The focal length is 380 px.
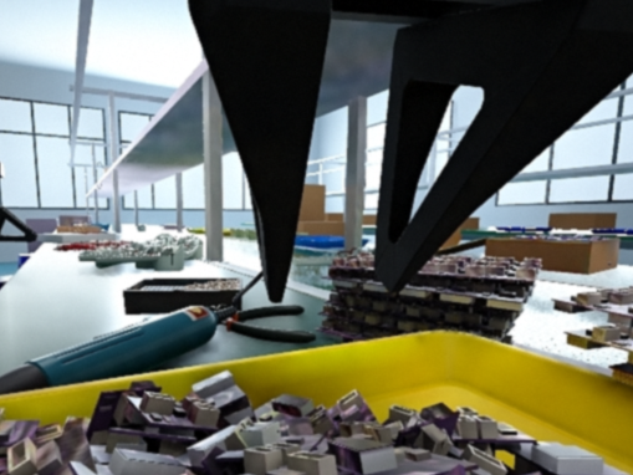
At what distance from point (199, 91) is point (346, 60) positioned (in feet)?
1.309

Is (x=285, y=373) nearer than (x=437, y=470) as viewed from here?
No

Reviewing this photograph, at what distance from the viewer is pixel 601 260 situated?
0.900 m

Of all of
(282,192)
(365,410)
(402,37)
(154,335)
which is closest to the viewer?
(282,192)

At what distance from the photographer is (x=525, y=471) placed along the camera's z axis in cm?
14.0

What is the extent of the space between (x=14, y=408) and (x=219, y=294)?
0.276 meters

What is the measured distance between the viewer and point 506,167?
9.2 cm

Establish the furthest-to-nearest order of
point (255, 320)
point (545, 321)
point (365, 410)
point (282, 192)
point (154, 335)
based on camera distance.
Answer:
1. point (545, 321)
2. point (255, 320)
3. point (154, 335)
4. point (365, 410)
5. point (282, 192)

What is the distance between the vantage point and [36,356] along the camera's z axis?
0.859ft

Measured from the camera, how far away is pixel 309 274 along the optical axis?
748mm

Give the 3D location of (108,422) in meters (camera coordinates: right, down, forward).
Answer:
(-0.082, 0.073, 0.132)

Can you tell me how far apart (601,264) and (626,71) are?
981mm

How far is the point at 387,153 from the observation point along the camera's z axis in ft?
0.424

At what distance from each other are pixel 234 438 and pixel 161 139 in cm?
169.1

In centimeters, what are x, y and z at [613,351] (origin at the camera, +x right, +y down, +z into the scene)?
(24.0, 9.7, 35.2)

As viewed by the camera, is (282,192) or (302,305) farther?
(302,305)

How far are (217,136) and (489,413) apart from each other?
2.669ft

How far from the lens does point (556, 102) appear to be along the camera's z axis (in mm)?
82

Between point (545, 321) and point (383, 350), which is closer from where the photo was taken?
point (383, 350)

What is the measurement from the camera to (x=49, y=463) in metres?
0.084

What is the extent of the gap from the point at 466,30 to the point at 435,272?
210 mm

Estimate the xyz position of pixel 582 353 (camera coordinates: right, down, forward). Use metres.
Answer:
(0.211, 0.097, 0.341)

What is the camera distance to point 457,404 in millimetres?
227
